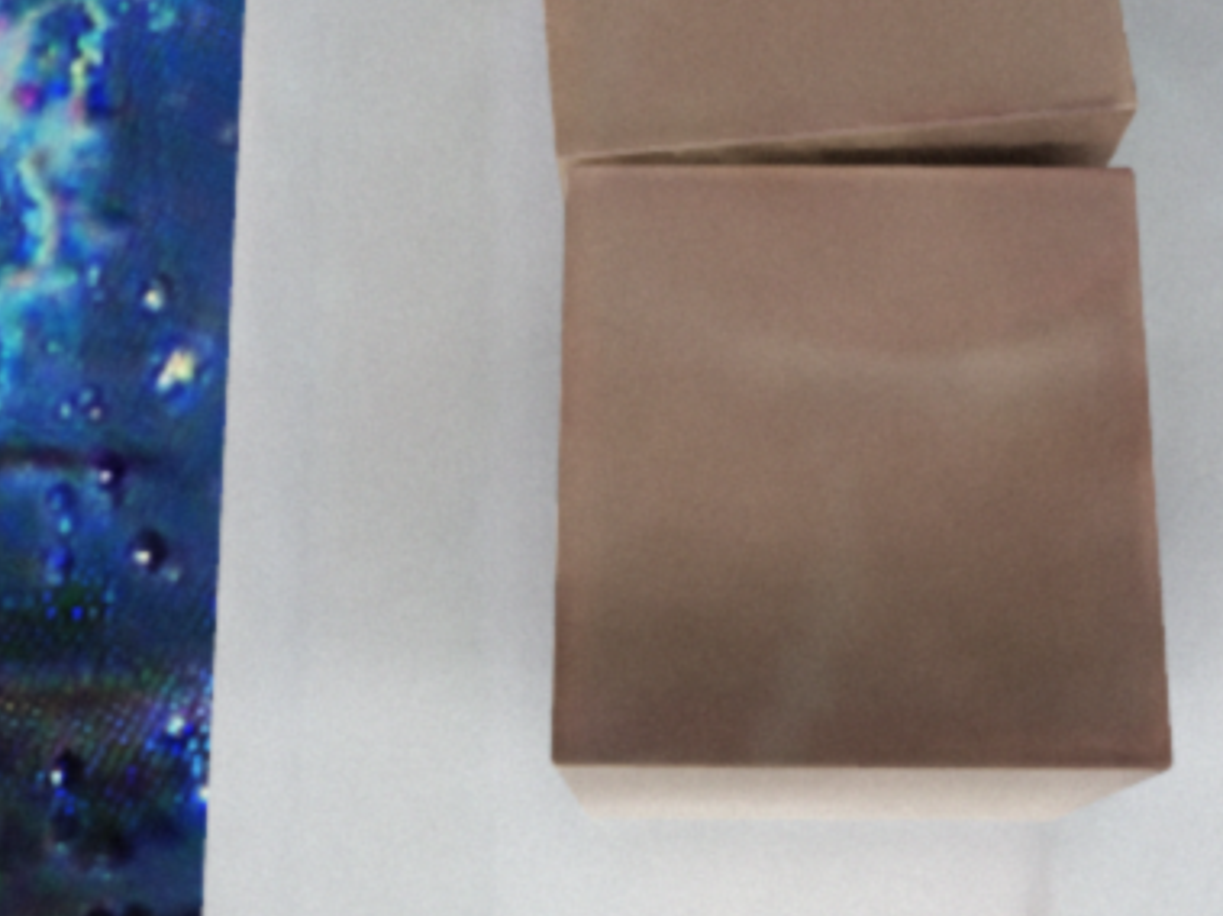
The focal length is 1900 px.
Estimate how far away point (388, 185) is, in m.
0.25
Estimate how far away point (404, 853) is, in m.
0.23
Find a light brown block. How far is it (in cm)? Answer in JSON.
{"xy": [859, 414], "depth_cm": 18.0}
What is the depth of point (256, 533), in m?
0.24
